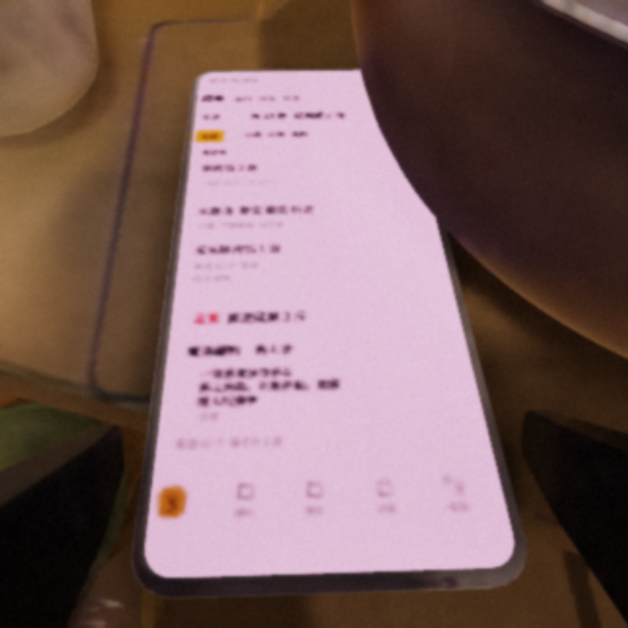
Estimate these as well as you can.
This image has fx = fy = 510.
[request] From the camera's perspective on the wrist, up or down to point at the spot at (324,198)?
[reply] Up.
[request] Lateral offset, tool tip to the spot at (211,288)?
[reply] Left 2.6 cm.
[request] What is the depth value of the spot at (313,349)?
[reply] 11.8 cm.
